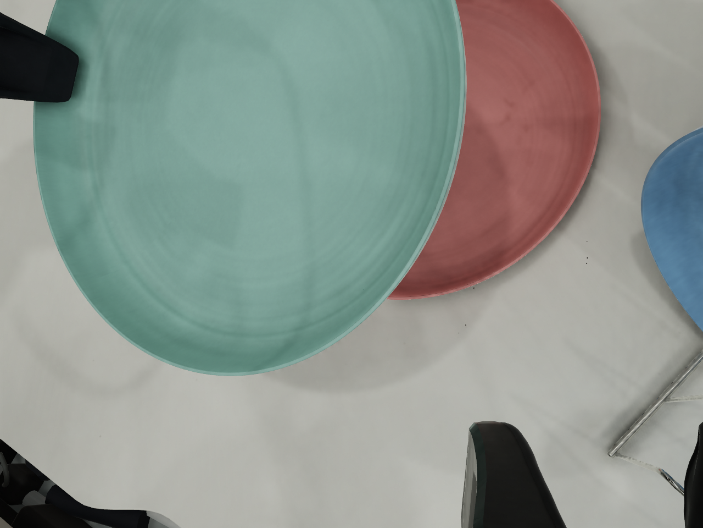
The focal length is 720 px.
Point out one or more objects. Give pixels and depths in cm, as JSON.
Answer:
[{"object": "plate rack", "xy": [641, 421], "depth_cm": 33.4}]

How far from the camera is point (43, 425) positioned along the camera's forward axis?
45.1 cm

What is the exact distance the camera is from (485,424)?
0.11 meters

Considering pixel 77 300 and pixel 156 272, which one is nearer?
pixel 156 272

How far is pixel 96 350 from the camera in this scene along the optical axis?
1.486 ft

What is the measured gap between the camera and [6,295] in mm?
486

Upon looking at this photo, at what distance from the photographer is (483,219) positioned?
1.288 feet

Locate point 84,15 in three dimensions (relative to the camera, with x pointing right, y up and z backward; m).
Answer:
(-0.117, 0.109, -0.316)

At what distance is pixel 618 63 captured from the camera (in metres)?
0.40

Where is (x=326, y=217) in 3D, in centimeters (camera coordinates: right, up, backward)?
(-1.0, 1.8, -27.6)

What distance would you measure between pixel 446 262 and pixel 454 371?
0.06m

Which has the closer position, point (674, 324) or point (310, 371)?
point (674, 324)

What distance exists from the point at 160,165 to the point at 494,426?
24.4cm

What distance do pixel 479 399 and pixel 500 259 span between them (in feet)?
0.24

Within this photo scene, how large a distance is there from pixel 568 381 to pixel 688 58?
0.605ft

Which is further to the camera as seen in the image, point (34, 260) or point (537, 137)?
point (34, 260)

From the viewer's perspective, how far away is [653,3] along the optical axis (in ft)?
1.30

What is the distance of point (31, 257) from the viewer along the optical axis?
0.49 meters
